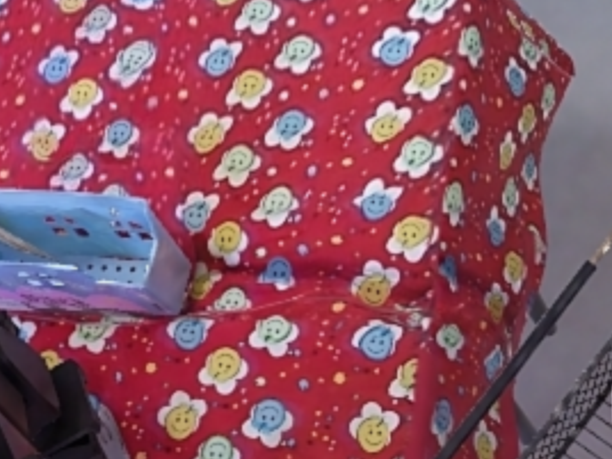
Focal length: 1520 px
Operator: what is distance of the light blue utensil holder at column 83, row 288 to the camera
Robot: 1.29 meters.
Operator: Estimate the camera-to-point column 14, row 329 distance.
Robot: 1.20 meters.
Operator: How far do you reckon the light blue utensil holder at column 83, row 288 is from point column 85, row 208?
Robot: 0.07 meters.
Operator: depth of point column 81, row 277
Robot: 1.26 meters.
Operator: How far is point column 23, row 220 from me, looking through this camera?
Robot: 1.33 meters.
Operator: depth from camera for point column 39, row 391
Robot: 1.08 meters.
